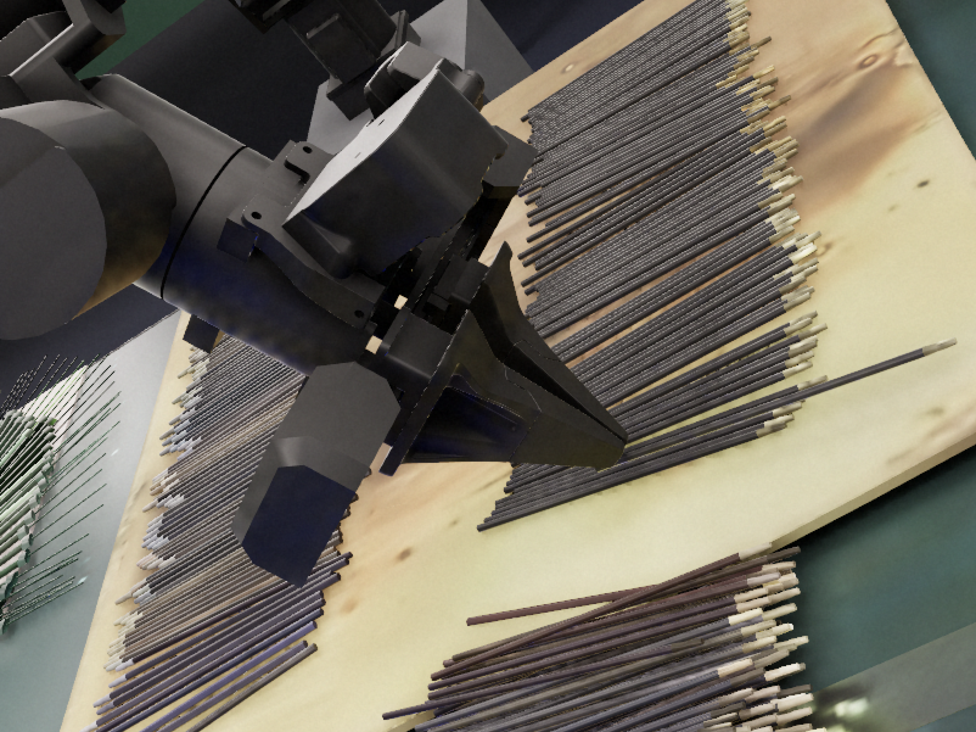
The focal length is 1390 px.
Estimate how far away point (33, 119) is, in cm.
35.5
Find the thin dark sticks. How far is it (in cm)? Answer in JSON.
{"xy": [592, 637], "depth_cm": 44.9}
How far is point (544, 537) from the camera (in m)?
0.51
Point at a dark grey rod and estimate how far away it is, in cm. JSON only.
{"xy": [567, 238], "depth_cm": 65.0}
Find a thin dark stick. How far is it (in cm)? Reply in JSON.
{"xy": [630, 456], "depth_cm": 47.9}
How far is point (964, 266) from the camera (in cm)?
47.4
